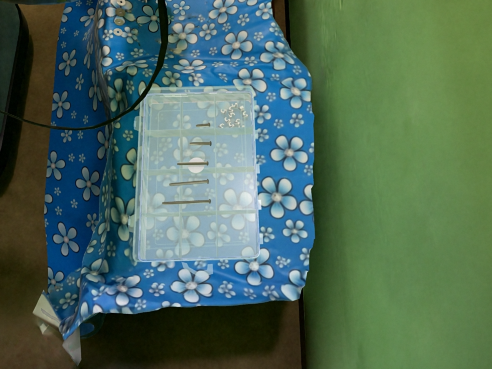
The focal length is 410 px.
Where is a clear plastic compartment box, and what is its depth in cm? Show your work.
Position in the image: (223, 217)
Endpoints: (191, 86), (196, 260)
Size in the image = √((196 - 191)² + (260 - 86)²) = 174 px
Real size ≈ 29.3 cm
Distance = focal length · real size / size in the image = 410 · 29.3 / 174 = 69.0 cm
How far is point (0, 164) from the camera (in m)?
0.877
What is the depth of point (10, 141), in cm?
91.3
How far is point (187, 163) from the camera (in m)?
0.654
